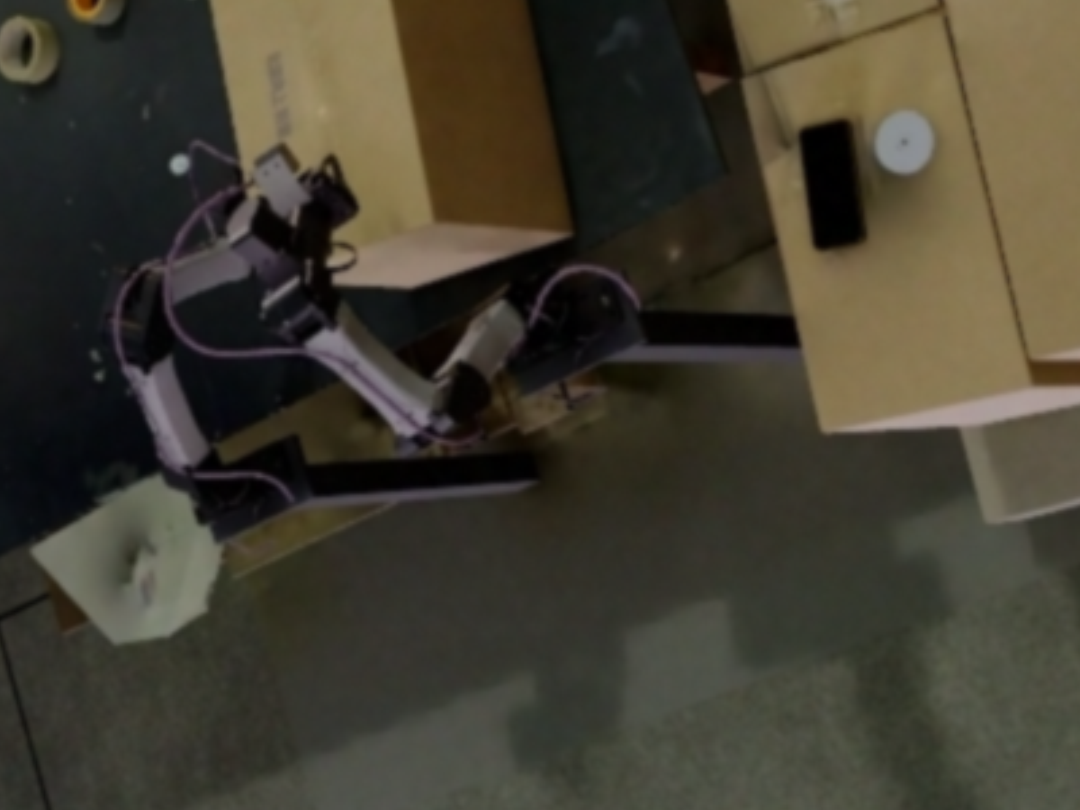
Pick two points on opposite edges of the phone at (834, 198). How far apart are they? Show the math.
Real size ~ 16.8 cm
Opposite edges: (824, 121), (841, 248)
Apparent size = sqrt((841 - 824)**2 + (248 - 121)**2) = 128 px
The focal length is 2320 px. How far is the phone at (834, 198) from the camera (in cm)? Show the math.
Distance = focal length * real size / apparent size = 2320 * 16.8 / 128 = 304.5 cm
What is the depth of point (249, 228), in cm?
271.2
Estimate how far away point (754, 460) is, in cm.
386.6
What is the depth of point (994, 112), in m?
2.891
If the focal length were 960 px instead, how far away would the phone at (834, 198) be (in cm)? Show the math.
Distance = focal length * real size / apparent size = 960 * 16.8 / 128 = 126.0 cm
